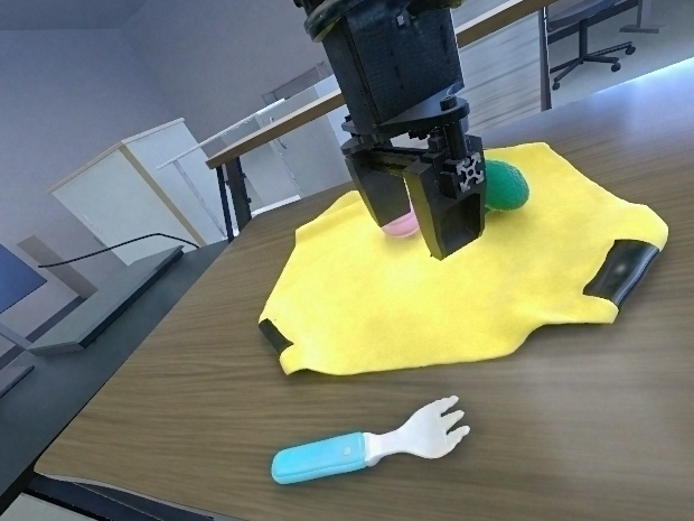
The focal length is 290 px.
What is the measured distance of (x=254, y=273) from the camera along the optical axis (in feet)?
1.19

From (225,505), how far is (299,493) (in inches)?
1.76

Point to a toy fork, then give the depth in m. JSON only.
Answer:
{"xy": [353, 455], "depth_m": 0.136}

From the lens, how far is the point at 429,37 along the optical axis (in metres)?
0.12

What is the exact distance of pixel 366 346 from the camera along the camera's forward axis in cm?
19.3

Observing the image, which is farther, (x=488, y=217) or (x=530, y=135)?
(x=530, y=135)

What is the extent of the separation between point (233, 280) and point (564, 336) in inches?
13.51

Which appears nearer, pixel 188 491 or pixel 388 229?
pixel 188 491

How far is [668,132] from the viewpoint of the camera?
0.784 ft

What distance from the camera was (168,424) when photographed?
8.58 inches

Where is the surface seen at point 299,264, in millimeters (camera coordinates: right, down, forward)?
(-54, 5, 326)

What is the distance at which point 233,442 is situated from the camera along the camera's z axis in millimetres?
181

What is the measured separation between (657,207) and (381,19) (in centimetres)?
20.8

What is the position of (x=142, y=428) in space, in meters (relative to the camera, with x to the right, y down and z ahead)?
(-0.161, 0.132, 0.226)

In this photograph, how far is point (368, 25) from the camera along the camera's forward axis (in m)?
0.11

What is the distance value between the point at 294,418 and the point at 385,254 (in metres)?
0.15

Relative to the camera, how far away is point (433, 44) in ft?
0.38

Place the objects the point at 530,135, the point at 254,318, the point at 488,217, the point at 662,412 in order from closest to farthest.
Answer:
the point at 662,412 < the point at 488,217 < the point at 254,318 < the point at 530,135
